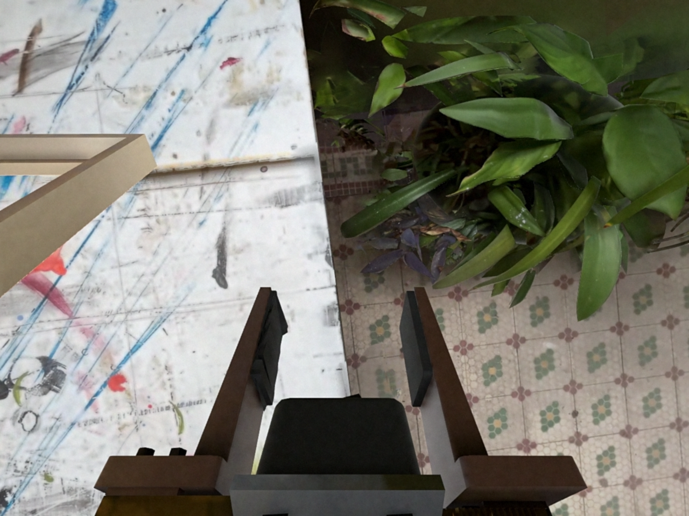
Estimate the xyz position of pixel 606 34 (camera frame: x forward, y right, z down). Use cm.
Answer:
(82.3, 71.3, -60.7)

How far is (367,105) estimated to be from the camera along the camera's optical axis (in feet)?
3.427

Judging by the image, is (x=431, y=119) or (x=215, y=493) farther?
(x=431, y=119)

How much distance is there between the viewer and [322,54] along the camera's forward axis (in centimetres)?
73.9

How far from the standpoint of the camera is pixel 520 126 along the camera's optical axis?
0.334 m

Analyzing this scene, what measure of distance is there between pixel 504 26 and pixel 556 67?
0.404 feet

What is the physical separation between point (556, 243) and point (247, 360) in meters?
0.422

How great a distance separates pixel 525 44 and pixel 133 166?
1.035 m

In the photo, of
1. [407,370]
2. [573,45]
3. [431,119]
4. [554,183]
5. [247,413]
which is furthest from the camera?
[431,119]

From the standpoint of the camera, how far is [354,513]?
0.128 ft

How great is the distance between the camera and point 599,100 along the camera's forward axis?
0.541 metres

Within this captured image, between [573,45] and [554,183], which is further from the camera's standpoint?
[554,183]

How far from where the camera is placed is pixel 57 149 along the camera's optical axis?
160 mm

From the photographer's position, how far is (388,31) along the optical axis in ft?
2.276

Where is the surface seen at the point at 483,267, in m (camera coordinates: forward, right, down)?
(0.514, 0.235, 0.017)

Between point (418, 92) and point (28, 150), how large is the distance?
105.6 centimetres

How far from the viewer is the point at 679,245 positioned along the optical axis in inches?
23.69
